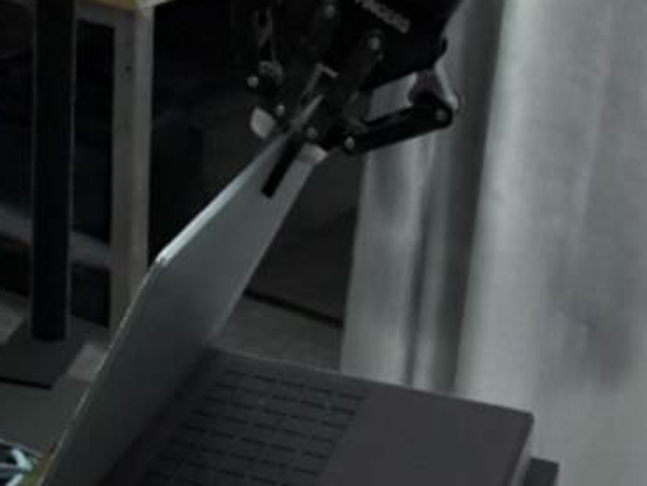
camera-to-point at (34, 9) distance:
1.2m.
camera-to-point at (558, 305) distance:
2.6m.
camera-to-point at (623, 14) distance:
2.4m.
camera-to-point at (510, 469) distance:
0.9m.
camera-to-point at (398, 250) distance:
2.7m.
